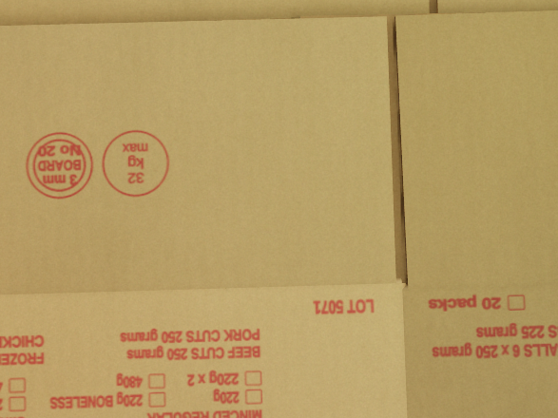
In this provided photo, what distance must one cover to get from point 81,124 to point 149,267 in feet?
0.247

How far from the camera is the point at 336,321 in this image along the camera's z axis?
1.200ft

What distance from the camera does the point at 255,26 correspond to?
14.62 inches

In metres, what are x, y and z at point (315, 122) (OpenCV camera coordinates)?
(0.017, -0.042, 0.370)

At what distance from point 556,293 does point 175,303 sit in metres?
0.180

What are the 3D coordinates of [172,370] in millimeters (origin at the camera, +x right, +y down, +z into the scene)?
(-50, 76, 363)

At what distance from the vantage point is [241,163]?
368mm

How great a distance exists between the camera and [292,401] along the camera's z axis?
1.193ft

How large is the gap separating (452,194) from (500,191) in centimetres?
2.3

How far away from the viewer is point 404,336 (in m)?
0.366

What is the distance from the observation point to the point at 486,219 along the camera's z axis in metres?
0.369

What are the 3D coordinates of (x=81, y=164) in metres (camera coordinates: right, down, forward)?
(-0.094, -0.021, 0.367)

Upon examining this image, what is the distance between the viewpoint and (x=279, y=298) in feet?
1.200

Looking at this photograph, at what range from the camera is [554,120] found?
0.371m

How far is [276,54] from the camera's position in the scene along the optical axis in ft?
1.217

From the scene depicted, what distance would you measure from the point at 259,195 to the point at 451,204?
0.298ft
